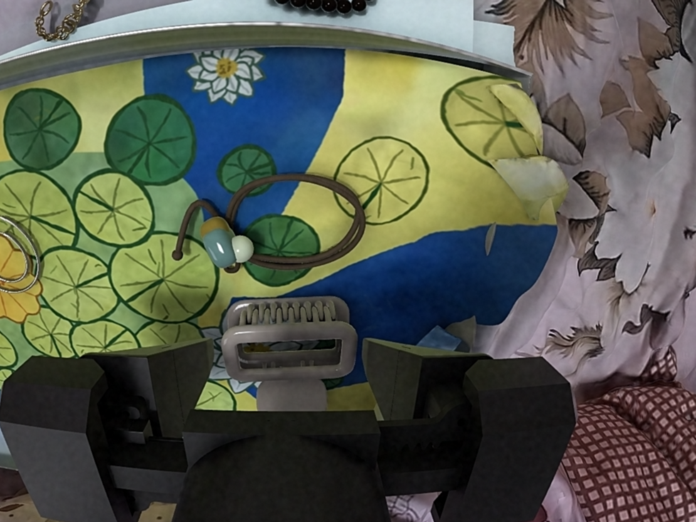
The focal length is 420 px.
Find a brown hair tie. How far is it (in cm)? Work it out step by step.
Position in the image: (236, 249)
Edge pixels: (180, 227), (365, 218)
Size in the image = √((365 - 180)² + (227 - 218)²) = 185 px
Physical size ≈ 7.9 cm
Depth = focal length × physical size / size in the image = 420 × 7.9 / 185 = 17.9 cm
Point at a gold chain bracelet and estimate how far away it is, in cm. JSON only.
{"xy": [75, 15], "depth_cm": 12.0}
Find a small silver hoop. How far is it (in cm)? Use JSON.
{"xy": [24, 250], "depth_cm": 17.9}
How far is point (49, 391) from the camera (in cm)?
10.6
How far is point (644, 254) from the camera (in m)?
0.207
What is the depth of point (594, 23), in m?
0.115
